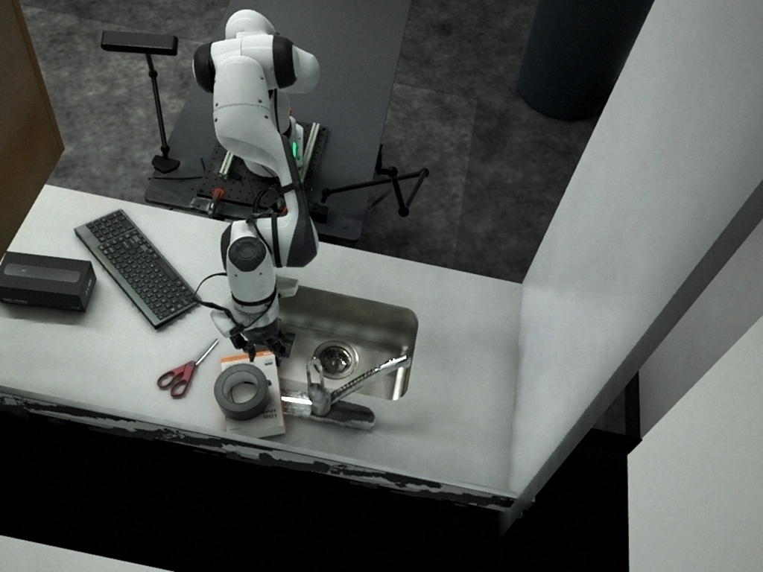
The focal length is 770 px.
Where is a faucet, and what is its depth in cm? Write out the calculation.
Location: (374, 375)
Opposite edges: (313, 411), (410, 356)
Span in pixels = √((410 - 313)² + (411 - 356)²) = 112 px
Physical span ≈ 25.1 cm
Depth = focal length · physical span / span in pixels = 770 · 25.1 / 112 = 172.6 cm
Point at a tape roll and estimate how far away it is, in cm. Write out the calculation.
Location: (255, 408)
Opposite edges: (229, 366), (255, 417)
Span in pixels = √((255 - 229)² + (417 - 366)²) = 57 px
Physical span ≈ 12.7 cm
Depth = focal length · physical span / span in pixels = 770 · 12.7 / 57 = 171.6 cm
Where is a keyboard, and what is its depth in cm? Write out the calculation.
Location: (119, 251)
Opposite edges: (116, 282), (157, 248)
Span in pixels = √((157 - 116)² + (282 - 248)²) = 53 px
Physical span ≈ 14.0 cm
Depth = focal length · physical span / span in pixels = 770 · 14.0 / 53 = 203.4 cm
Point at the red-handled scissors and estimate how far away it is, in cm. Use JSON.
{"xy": [179, 370], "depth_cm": 179.2}
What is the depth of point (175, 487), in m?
2.484
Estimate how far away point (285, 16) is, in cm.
264.0
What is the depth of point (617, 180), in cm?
135.6
